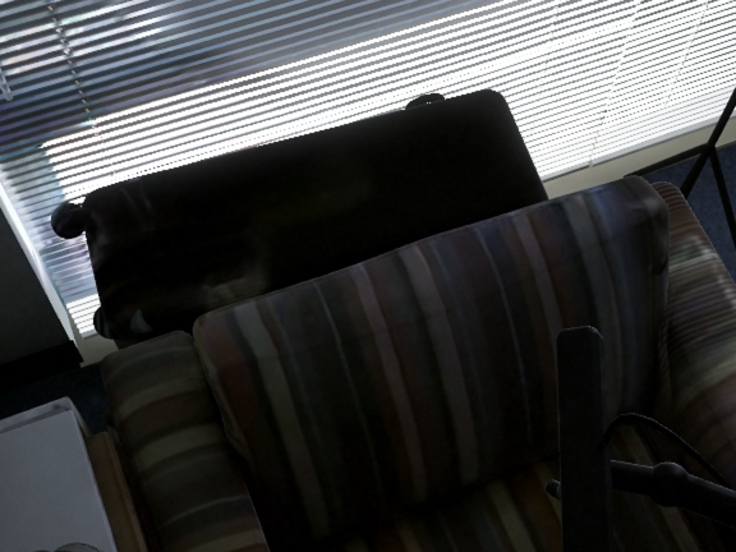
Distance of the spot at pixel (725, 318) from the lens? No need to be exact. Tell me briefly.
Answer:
About 1.5 m.
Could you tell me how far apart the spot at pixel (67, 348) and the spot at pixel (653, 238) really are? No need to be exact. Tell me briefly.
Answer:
Roughly 1.1 m in a straight line.
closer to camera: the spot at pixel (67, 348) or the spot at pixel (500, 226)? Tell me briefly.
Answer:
Closer: the spot at pixel (500, 226)
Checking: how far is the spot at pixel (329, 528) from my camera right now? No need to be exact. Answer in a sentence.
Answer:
I'd estimate 1.5 m.
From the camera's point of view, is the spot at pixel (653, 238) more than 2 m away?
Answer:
Nope.
